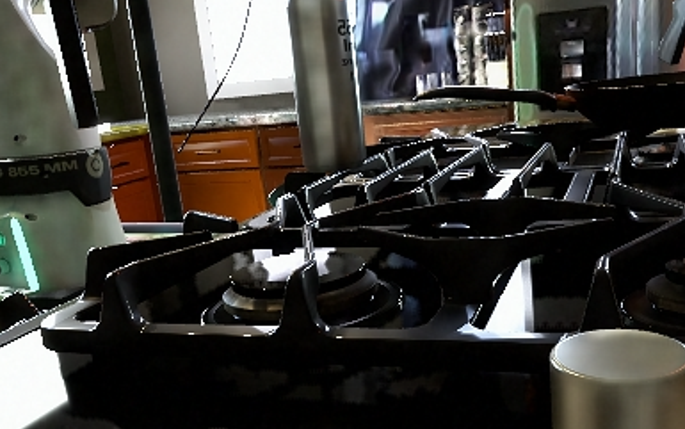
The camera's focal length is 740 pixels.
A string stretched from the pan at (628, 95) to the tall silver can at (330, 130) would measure 27.8 cm.
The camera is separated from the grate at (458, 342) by 30.0 cm.
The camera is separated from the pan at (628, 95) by 68.2 cm.
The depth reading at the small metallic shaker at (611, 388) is 11.9 cm.
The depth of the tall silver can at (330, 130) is 63.6 cm.
